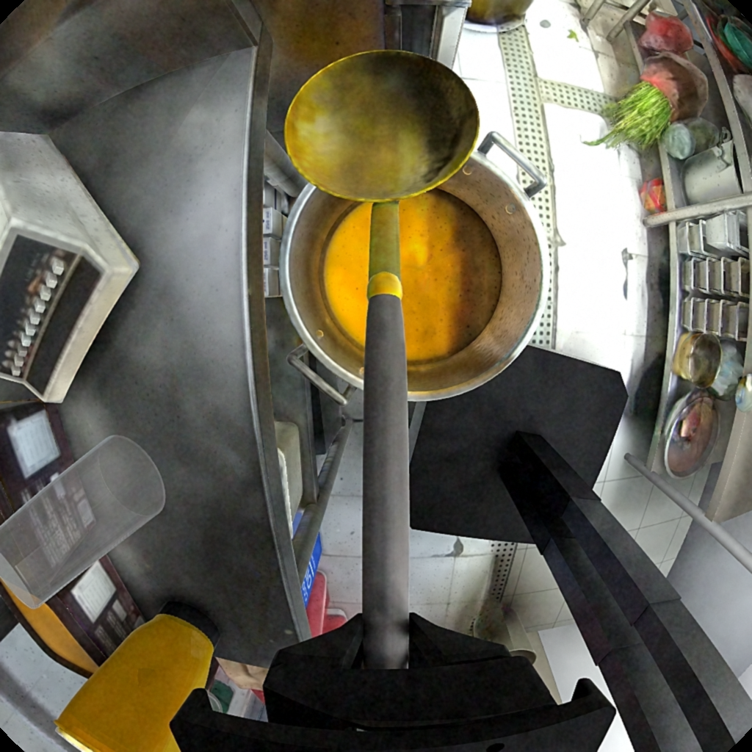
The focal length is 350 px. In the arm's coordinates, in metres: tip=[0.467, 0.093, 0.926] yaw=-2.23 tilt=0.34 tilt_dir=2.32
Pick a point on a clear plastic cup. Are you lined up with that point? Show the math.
Clear plastic cup: at (96, 512)
Where the gripper would land: (394, 342)
Gap right in the picture ≈ -0.220 m
Gap up in the picture ≈ 0.000 m
Picture right, in the arm's axes = (cos(yaw), sin(yaw)) = (cos(-2.23), sin(-2.23)) = (-0.612, -0.790)
Picture up, in the arm's axes = (-sin(yaw), cos(yaw)) = (0.790, -0.612)
Move = gap right × picture right + gap up × picture up = -0.220 × (-0.612, -0.790) + 0.000 × (0.790, -0.612) = (0.135, 0.174) m
Goal = tip + move = (0.467, 0.093) + (0.135, 0.174) = (0.602, 0.267) m
Distance to move = √(0.135² + 0.174²) = 0.220 m
Lined up (within 0.02 m)? 0.220 ≥ 0.02, so no
